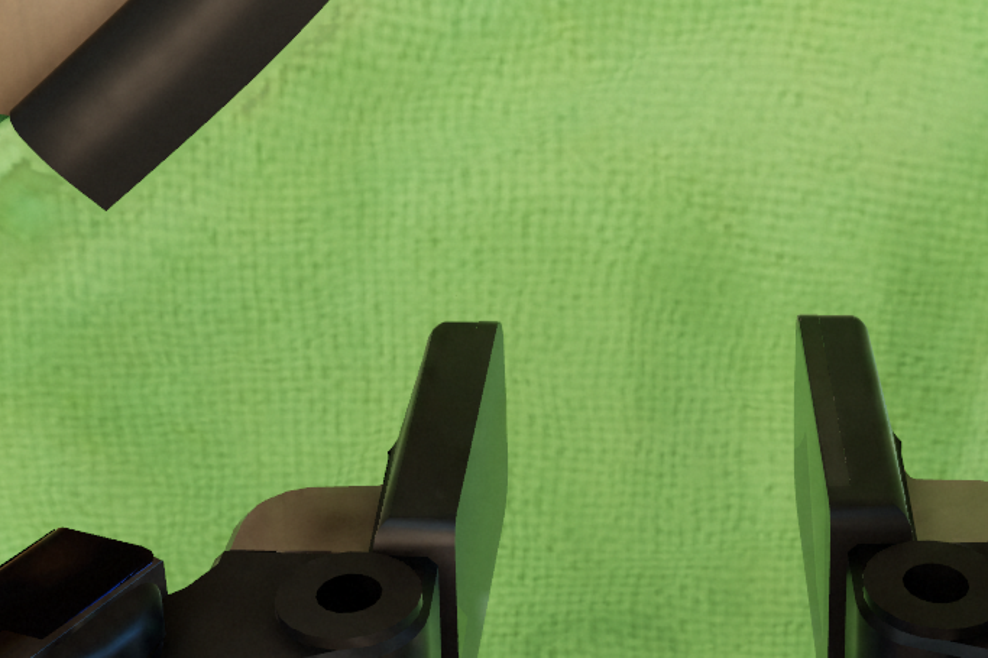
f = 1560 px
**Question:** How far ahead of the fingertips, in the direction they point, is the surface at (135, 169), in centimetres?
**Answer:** 5.5 cm in the pointing direction.

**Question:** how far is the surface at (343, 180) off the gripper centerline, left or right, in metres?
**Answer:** From here, 0.042 m to the left.

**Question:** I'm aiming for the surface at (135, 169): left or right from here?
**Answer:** Left, I think.

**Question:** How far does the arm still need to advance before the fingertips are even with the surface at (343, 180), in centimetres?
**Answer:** Estimated 5.6 cm.

